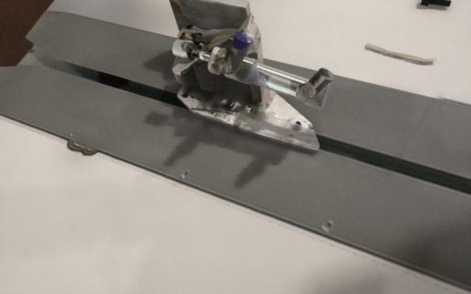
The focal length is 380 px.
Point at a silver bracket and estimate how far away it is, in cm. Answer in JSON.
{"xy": [219, 71], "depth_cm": 23.4}
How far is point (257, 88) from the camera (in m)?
0.294
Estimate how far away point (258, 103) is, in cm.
30.9
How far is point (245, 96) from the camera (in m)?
0.314
